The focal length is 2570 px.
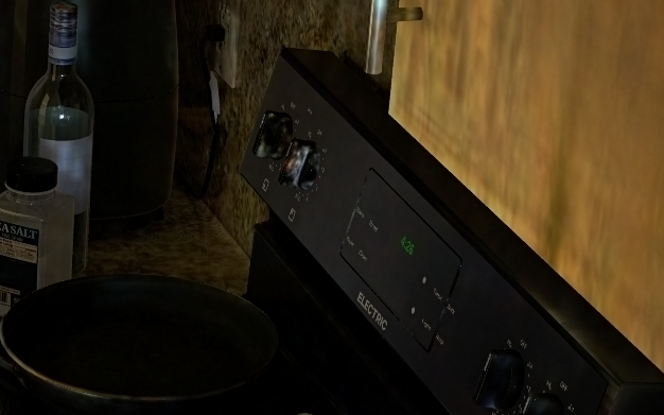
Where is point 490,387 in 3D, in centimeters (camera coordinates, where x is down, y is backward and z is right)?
(14.8, -210.0, 13.0)

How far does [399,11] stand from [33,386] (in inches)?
33.72

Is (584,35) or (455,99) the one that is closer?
(584,35)

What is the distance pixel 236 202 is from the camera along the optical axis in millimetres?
2978

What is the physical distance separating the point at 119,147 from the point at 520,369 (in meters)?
0.944

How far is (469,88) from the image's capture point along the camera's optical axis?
1649mm

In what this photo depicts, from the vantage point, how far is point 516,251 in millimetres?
2192

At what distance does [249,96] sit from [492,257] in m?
0.788

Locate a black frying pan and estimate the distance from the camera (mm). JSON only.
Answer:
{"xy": [50, 347], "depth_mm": 2556}

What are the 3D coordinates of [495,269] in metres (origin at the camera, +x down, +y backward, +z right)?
(0.052, -2.163, 0.138)

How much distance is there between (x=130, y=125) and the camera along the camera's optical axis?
292.0 centimetres

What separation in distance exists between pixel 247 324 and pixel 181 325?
0.248 ft

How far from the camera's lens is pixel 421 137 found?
1725 mm

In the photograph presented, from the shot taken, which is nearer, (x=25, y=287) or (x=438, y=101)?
(x=438, y=101)

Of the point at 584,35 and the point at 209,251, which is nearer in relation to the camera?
the point at 584,35

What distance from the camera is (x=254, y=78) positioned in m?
2.890

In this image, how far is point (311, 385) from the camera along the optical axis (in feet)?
8.301

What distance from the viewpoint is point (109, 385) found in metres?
2.491
